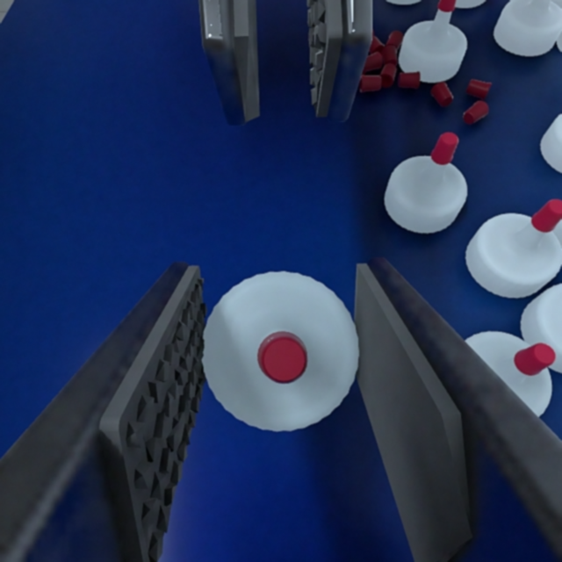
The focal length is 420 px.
**Can you tell if the finished cap seen at (534, 259) is more than 0.4m away from the camera?
Options: Yes | No**
No

**What is the distance between the finished cap seen at (534, 259) and the surface at (519, 222), measured point to point?**
0.018m

**What distance is the surface at (445, 174) from the camera at?
Options: 0.303m | 0.182m**
0.182m

**So how far away from us is the surface at (199, 457) in this picture?
Options: 0.149m | 0.081m**
0.149m

**Taking 0.1m as the threshold, is the surface at (307, 376) beyond it from the camera?
Options: No | Yes**
No

**What's nearer the camera in this picture, the surface at (240, 397) or the surface at (519, 222)?
Options: the surface at (519, 222) | the surface at (240, 397)**
the surface at (240, 397)

